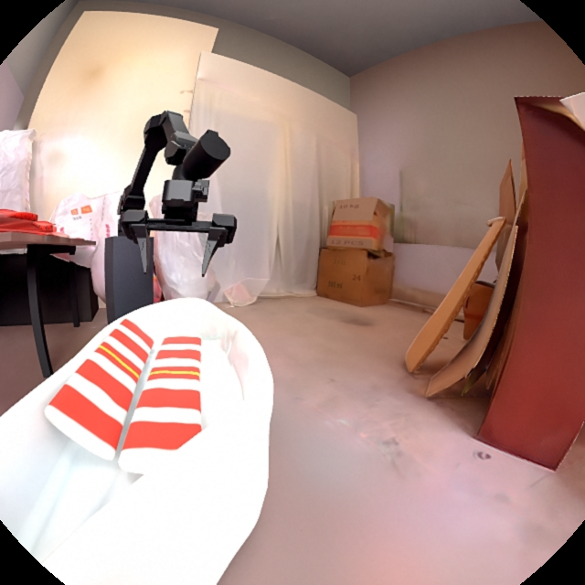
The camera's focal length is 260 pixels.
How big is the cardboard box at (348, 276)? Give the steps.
True size ~ 64.0 cm
Endpoints: (317, 274), (390, 279)
Size in pixels = sqrt((390 - 317)**2 + (279 - 274)**2) = 73 px
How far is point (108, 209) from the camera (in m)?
1.054
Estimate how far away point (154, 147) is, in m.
0.547
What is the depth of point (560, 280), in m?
0.289
